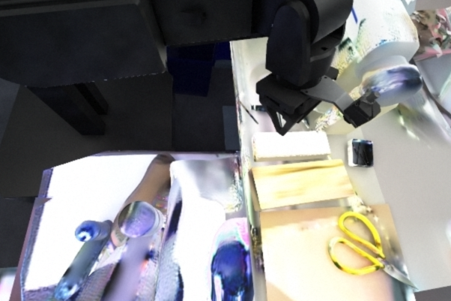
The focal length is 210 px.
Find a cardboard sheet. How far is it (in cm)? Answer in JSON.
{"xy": [315, 292], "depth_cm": 34.2}
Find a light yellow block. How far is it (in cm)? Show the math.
Location: (282, 181)
Endpoints: (297, 163), (303, 204)
Apparent span = √((303 − 297)² + (204 − 163)²) = 41 px
Actual span ≈ 7.2 cm
Depth = focal length × actual span / apparent span = 210 × 7.2 / 41 = 36.9 cm
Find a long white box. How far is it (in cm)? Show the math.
Location: (297, 145)
Endpoints: (252, 147), (328, 144)
Apparent span = √((328 − 252)² + (147 − 144)²) = 76 px
Actual span ≈ 15.5 cm
Depth = focal length × actual span / apparent span = 210 × 15.5 / 76 = 42.8 cm
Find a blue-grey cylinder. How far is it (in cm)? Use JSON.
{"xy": [74, 273], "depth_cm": 46.5}
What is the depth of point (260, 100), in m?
0.310
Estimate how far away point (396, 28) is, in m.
0.308
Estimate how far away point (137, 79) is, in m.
0.987
